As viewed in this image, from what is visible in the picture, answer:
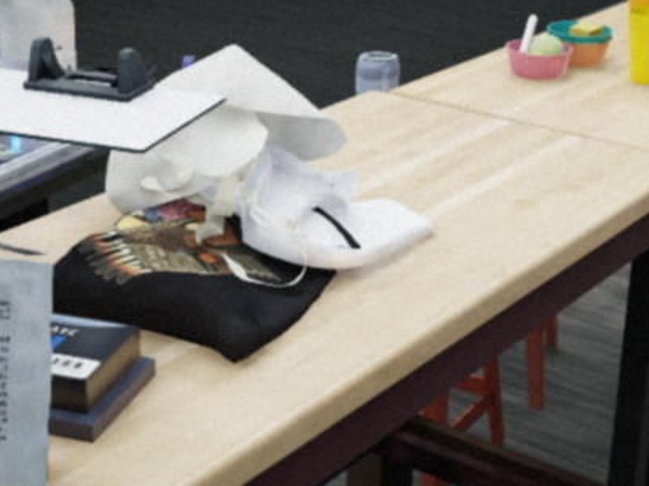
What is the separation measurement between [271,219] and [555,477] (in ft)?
3.522

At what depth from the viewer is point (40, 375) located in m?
1.154

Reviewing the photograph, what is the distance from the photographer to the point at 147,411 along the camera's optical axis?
1448 mm

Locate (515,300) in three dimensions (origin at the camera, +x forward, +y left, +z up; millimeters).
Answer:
(1798, -240, -72)

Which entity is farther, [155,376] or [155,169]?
[155,169]

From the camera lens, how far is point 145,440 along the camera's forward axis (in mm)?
1397

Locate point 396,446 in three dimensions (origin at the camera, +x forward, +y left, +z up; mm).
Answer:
(2672, -133, -379)

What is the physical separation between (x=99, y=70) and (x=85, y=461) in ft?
3.838

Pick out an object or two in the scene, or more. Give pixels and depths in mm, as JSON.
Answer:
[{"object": "flat white board", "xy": [40, 120], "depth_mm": 1517}]

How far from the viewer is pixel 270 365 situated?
1546 millimetres

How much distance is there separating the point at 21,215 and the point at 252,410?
866 mm

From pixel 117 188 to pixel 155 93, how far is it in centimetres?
23.1

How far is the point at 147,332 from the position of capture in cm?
161.5

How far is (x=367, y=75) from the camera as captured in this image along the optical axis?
111.91 inches

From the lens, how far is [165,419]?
4.706 ft

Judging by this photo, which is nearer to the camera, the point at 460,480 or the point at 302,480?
the point at 302,480

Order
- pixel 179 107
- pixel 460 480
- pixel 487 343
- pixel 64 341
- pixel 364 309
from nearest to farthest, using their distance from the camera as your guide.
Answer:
pixel 64 341 → pixel 179 107 → pixel 364 309 → pixel 487 343 → pixel 460 480

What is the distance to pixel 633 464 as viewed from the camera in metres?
2.356
